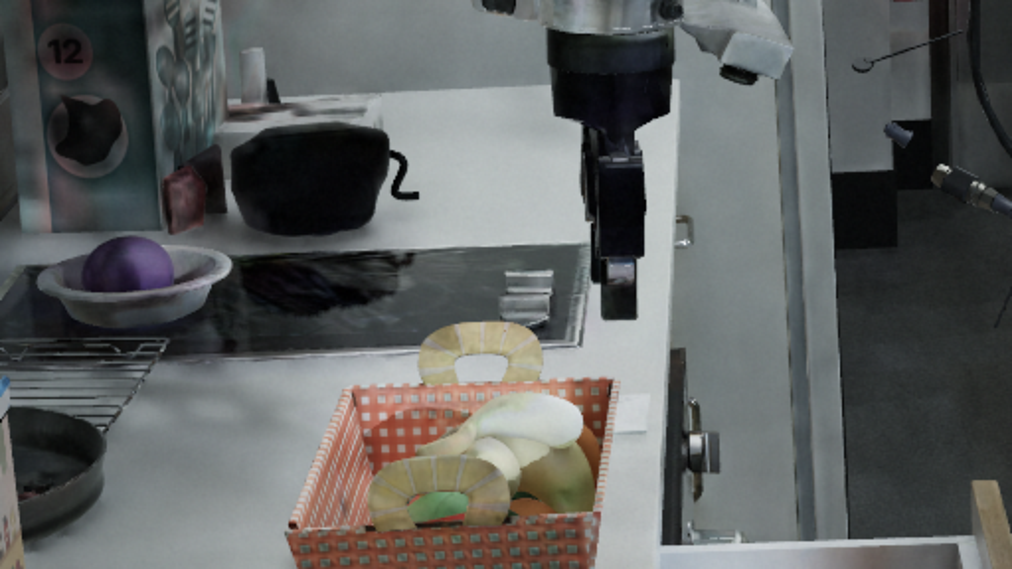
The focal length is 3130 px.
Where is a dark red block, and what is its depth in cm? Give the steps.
Pixel: (186, 216)
Endpoints: (183, 168), (189, 230)
Apparent size = sqrt((189 - 183)**2 + (230 - 168)**2) = 62 px
Physical size ~ 5.7 cm
Depth = focal length * physical size / apparent size = 3130 * 5.7 / 62 = 287.8 cm
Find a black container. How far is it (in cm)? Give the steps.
Pixel: (344, 170)
Endpoints: (231, 188), (406, 170)
Apparent size = sqrt((406 - 231)**2 + (188 - 170)**2) = 176 px
Physical size ~ 16.0 cm
Depth = focal length * physical size / apparent size = 3130 * 16.0 / 176 = 284.5 cm
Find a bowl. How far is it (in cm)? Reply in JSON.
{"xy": [56, 283], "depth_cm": 255.2}
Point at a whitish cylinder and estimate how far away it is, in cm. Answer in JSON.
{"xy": [255, 87], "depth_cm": 327.5}
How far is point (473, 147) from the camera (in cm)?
311.0
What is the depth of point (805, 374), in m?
3.523
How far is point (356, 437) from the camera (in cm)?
200.5
